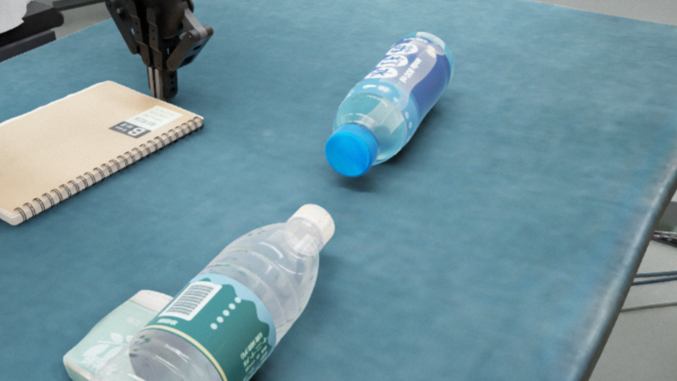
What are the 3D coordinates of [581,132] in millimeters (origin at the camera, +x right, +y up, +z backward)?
(229, 55, -742)

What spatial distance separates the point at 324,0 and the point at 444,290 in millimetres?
627

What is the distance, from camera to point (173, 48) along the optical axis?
774 mm

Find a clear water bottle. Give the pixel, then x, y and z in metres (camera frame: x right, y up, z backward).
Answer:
(200, 369), at (-0.072, -0.093, -0.410)

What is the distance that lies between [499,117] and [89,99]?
1.343ft

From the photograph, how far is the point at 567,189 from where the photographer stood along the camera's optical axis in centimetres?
65.6

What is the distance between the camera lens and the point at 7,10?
0.94 metres

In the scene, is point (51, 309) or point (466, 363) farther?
point (51, 309)

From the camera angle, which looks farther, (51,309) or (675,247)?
(675,247)

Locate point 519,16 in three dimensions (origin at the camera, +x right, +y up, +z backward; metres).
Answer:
(0.234, 0.224, -1.011)

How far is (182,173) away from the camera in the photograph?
2.247 feet

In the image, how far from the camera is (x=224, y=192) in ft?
2.16

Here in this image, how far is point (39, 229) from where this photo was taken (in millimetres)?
615

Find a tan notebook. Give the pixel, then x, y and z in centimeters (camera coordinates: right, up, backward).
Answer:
[109, 128], at (-21.4, 5.8, -73.6)

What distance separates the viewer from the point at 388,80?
2.241ft

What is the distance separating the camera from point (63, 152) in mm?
699

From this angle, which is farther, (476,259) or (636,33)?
(636,33)

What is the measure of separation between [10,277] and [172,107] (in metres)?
0.26

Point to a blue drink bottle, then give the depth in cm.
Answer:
(417,88), 69.9 cm

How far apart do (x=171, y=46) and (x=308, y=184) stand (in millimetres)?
214
